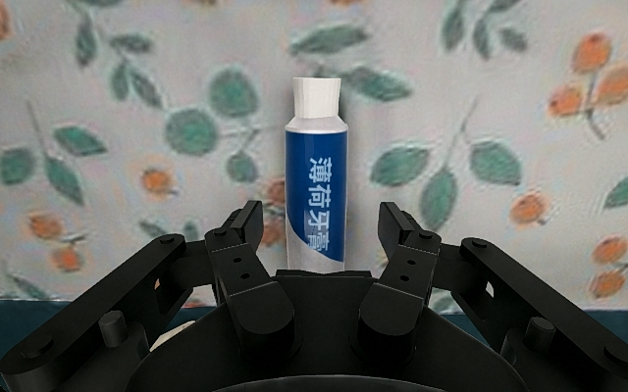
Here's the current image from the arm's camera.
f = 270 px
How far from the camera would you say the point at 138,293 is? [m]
0.081m.
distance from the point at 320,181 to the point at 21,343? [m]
0.123m.
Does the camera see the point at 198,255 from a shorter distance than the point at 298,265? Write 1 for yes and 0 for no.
1
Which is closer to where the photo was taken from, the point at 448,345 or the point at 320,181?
The point at 448,345.
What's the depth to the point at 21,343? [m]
0.060m.
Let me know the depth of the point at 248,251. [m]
0.088m.
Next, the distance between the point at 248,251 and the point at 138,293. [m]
0.034m.
